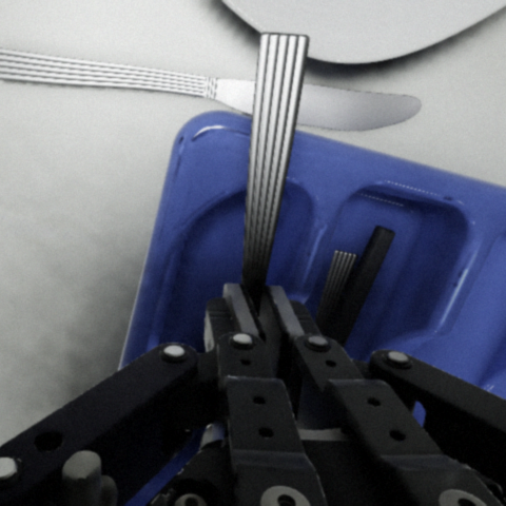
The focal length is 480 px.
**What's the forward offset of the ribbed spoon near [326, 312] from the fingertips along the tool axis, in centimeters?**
8.7 centimeters

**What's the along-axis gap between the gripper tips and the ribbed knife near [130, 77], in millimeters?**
103 millimeters

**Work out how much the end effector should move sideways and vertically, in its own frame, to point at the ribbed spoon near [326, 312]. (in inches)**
right: 2.3 inches, down: 1.8 inches

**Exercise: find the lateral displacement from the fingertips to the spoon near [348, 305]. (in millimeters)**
right: 67 millimeters

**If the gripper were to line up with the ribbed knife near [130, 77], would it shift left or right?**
left

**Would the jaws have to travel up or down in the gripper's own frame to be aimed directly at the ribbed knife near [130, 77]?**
up

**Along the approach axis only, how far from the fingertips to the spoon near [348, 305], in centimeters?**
7.8 centimeters

